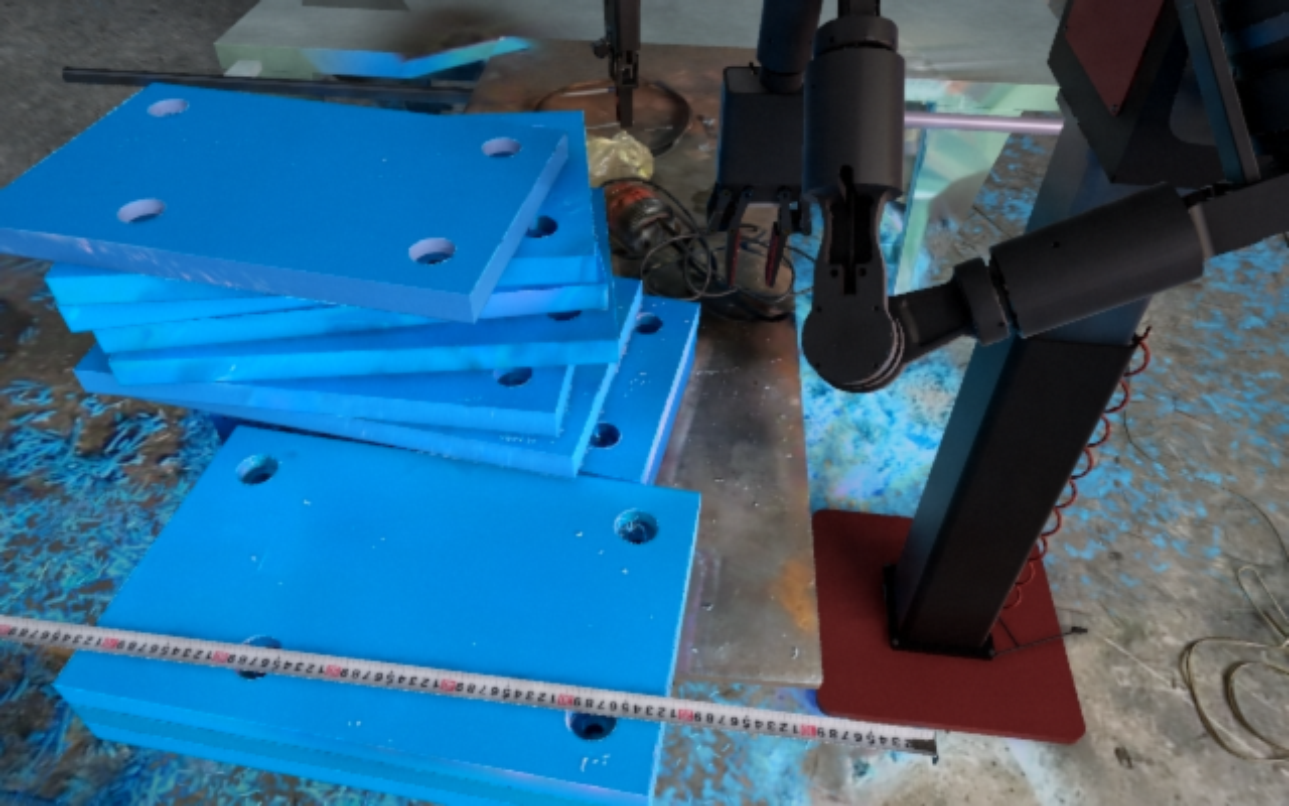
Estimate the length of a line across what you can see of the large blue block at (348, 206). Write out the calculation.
Real size ≈ 50.8 cm
Endpoints: (28, 170), (527, 227)
Size in the image = sqrt((527 - 28)^2 + (227 - 170)^2) = 502 px
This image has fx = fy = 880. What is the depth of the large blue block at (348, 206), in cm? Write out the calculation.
Distance = focal length * real size / size in the image = 880 * 50.8 / 502 = 89.1 cm
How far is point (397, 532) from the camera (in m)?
0.845
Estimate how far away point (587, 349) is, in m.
0.908
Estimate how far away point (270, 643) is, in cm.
77.2
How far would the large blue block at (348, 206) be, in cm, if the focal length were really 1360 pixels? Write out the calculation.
Distance = focal length * real size / size in the image = 1360 * 50.8 / 502 = 137.6 cm
